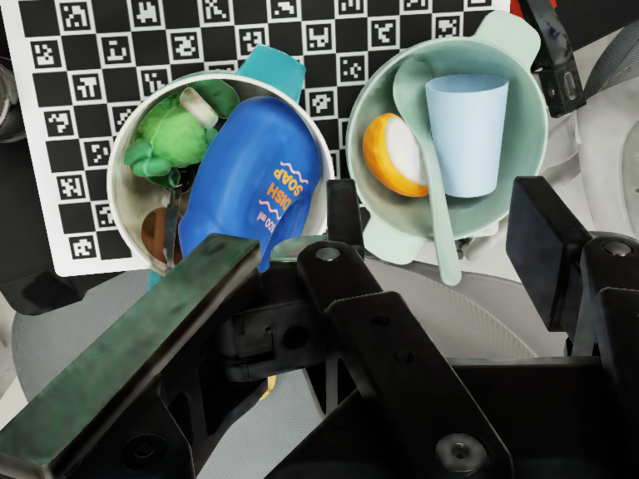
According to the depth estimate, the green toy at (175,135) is 38.1 cm from the camera.
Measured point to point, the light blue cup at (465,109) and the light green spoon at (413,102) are 4.3 cm apart.
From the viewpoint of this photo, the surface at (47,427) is 8.2 cm away.
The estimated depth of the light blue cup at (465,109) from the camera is 38.3 cm.
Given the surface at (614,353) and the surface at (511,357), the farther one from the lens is the surface at (511,357).
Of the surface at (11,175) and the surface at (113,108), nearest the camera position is the surface at (113,108).
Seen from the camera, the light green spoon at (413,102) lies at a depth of 41.6 cm.
